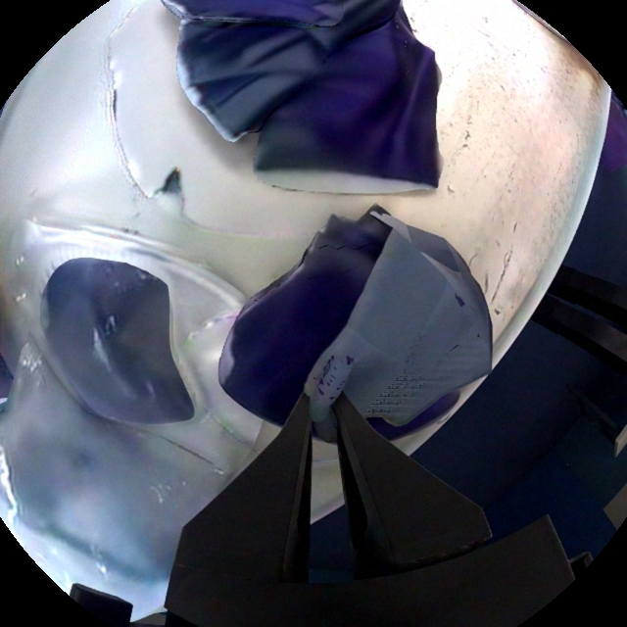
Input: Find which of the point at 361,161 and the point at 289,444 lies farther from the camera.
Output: the point at 361,161
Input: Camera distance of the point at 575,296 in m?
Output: 0.377 metres
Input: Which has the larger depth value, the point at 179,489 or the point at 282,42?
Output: the point at 179,489
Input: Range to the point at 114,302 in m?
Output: 0.179 metres
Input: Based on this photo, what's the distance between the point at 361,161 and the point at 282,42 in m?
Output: 0.115 metres
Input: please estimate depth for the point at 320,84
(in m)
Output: 0.132 metres
